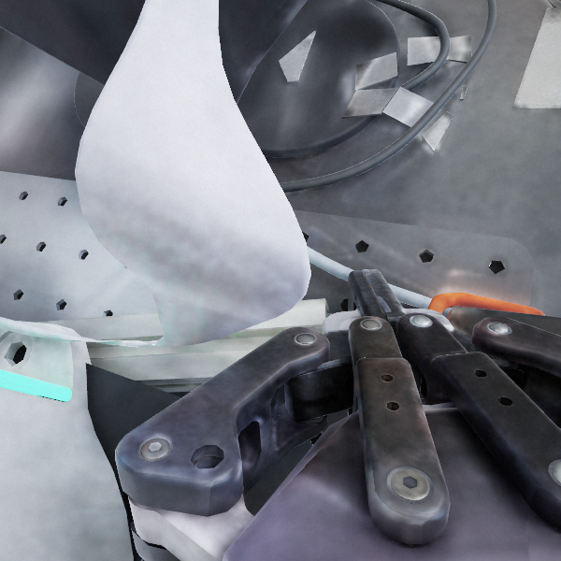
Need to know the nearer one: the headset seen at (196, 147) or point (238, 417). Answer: the headset seen at (196, 147)
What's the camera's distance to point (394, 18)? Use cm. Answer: 25.1 cm
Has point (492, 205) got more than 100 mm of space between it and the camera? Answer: yes
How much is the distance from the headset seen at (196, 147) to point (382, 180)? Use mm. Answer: 173 mm
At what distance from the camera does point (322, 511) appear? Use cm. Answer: 7.6 cm
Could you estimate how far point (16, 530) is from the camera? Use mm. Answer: 109 mm
